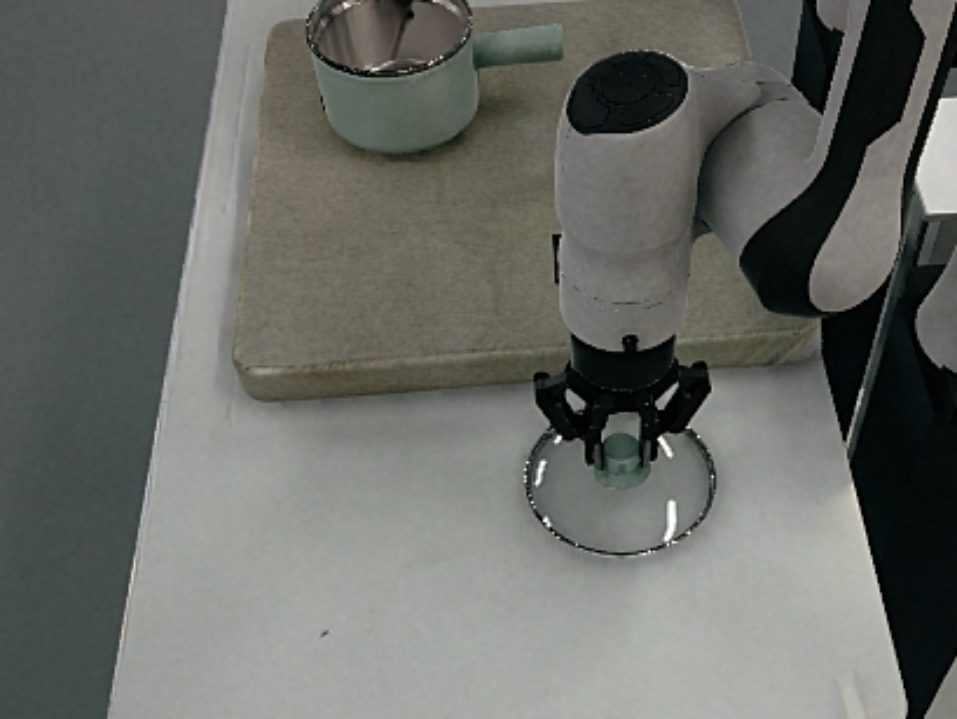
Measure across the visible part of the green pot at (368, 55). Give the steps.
Physical size: about 23.4 cm
Opposite edges: (318, 82), (556, 25)
Apparent size = sqrt((556 - 318)^2 + (82 - 25)^2) = 245 px
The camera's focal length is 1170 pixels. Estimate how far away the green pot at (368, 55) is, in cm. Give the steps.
Distance = focal length * physical size / apparent size = 1170 * 23.4 / 245 = 111.7 cm
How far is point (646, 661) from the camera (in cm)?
89.4
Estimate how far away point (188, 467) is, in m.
1.004
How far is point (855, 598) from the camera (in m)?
0.923
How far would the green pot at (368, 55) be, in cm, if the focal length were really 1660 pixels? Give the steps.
Distance = focal length * physical size / apparent size = 1660 * 23.4 / 245 = 158.5 cm
